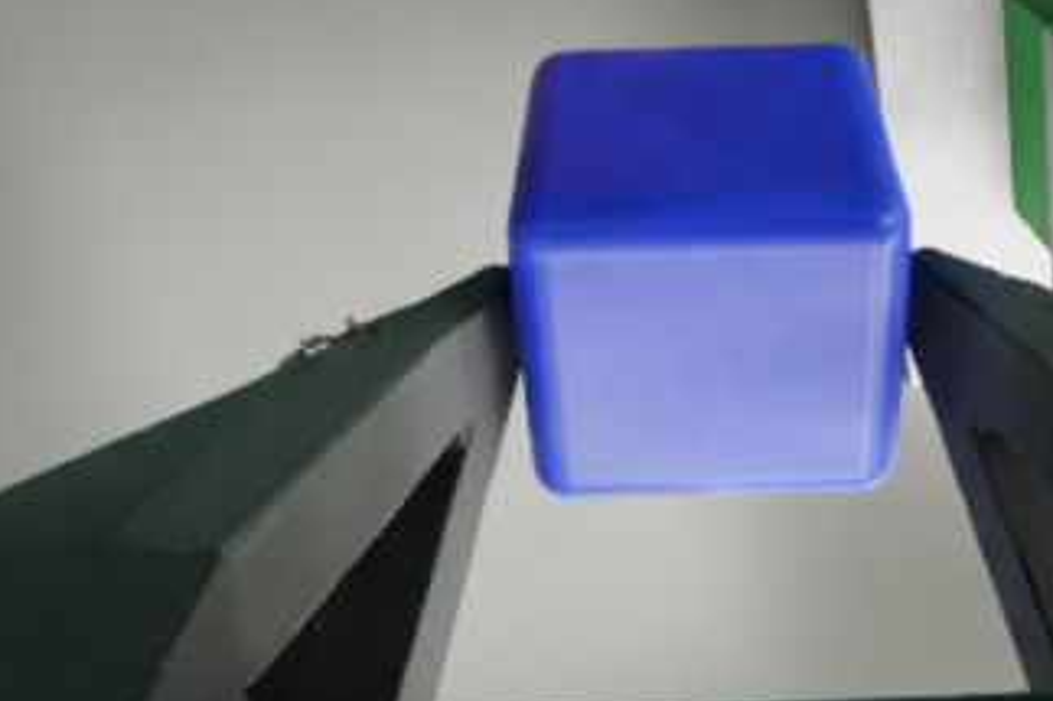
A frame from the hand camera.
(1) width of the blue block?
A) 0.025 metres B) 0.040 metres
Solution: B
